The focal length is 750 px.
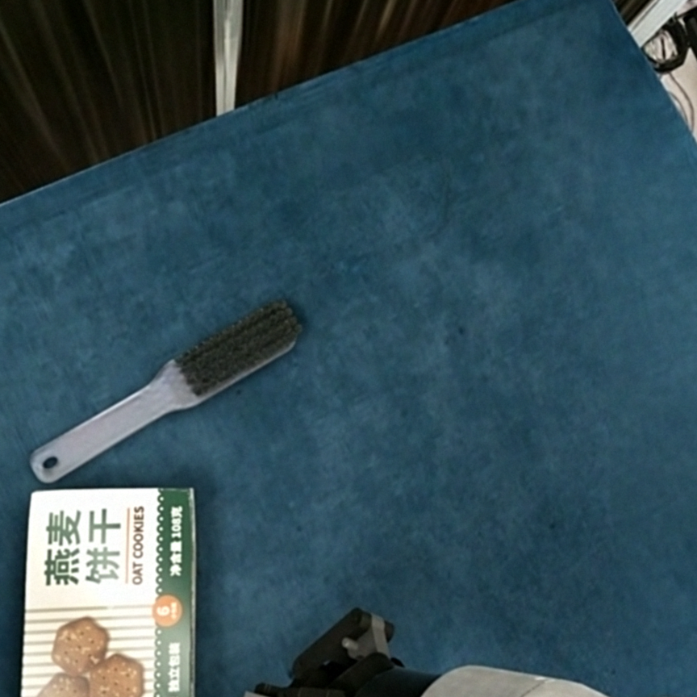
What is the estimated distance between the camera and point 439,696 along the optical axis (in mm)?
300

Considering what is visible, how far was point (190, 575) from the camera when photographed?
46.7 centimetres

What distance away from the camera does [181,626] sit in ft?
1.512

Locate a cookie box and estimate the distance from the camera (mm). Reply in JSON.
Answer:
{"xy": [97, 557], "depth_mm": 461}

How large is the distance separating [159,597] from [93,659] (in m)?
0.052

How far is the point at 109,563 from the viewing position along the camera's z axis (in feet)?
1.513

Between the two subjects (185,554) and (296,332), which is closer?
(185,554)

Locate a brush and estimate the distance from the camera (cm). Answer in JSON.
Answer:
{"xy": [270, 339], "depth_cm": 52.4}

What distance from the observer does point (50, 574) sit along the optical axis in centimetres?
45.4

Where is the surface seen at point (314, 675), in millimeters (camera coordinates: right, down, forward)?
(-19, 182, 414)

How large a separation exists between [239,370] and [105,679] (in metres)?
0.212

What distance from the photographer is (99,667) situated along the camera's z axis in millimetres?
450

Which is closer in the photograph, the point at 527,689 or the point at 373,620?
the point at 527,689

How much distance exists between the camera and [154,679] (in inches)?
17.85

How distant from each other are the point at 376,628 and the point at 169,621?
5.58 inches

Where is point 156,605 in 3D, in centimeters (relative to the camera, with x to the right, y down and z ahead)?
(-12.0, 16.0, 46.1)

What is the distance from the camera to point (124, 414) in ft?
1.696

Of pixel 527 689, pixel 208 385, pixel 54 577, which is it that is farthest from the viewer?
pixel 208 385

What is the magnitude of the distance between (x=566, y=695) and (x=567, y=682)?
0.046 ft
